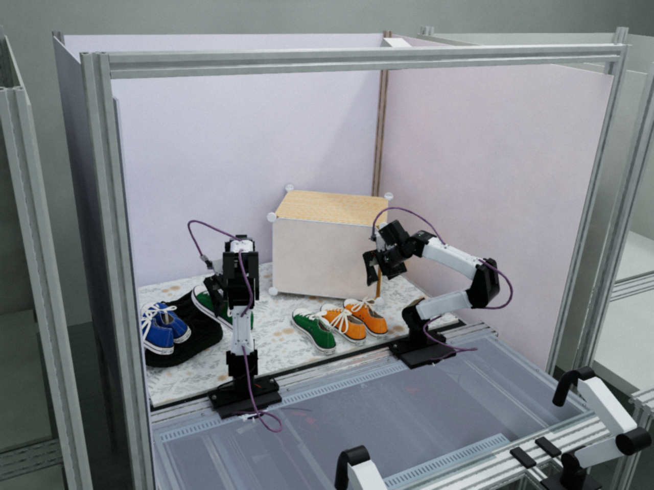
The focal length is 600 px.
- Checking: how far is the orange shoe near (359,308) from my camera right now?
Options: 3.33 m | 1.33 m | 2.11 m | 0.84 m
- 2.11 m
- please estimate depth for the green shoe near (301,319)
Options: 8.08 m | 4.08 m | 2.06 m | 16.01 m
- 2.06 m
- Find the distance between the blue shoe near (155,342) and the camera.
Options: 1.80 m | 0.82 m
- 1.80 m
- does the camera sit more than 5 m from the spot at (342,306)
Options: No | Yes
- No
- Between the spot at (614,182) and the spot at (40,27), which is at greater depth?
Options: the spot at (40,27) | the spot at (614,182)
- the spot at (40,27)
